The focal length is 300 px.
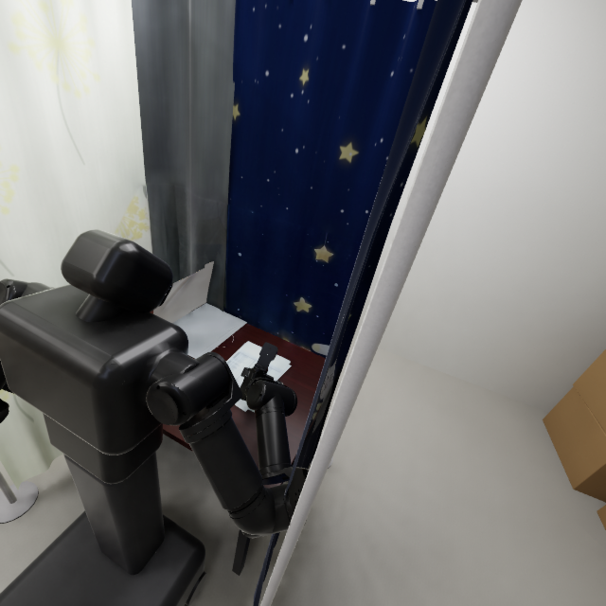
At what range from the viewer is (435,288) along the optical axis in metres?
2.28

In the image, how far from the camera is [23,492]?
4.260ft

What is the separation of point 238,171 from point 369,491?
65.94 inches

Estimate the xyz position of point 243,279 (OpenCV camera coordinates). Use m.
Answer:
(-0.259, -0.102, 1.314)

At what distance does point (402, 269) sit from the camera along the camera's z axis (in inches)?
10.16

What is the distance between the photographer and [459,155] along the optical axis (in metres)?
1.88

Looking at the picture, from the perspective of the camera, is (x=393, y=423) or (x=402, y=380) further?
(x=402, y=380)

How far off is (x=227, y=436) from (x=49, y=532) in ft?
4.32

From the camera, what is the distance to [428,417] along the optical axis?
6.937ft

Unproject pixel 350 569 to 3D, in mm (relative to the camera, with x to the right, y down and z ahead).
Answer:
(207, 1153, 1299)

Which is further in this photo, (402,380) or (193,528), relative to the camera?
(402,380)

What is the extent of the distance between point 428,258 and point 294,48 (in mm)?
1676

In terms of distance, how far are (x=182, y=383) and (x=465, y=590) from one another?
165.7 cm

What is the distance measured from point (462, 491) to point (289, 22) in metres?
2.26

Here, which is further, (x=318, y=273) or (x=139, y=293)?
(x=318, y=273)

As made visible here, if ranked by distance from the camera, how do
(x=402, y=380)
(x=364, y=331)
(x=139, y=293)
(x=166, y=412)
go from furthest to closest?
(x=402, y=380), (x=139, y=293), (x=166, y=412), (x=364, y=331)

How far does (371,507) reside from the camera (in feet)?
5.03

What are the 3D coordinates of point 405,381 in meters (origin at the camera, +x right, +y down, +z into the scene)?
(0.817, 0.621, 2.387)

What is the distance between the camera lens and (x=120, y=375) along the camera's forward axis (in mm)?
486

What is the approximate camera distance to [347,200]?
100.0 centimetres

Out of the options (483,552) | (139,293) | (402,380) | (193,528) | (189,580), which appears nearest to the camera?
(139,293)

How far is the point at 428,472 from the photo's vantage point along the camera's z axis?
1752mm

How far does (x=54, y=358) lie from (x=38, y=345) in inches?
1.71
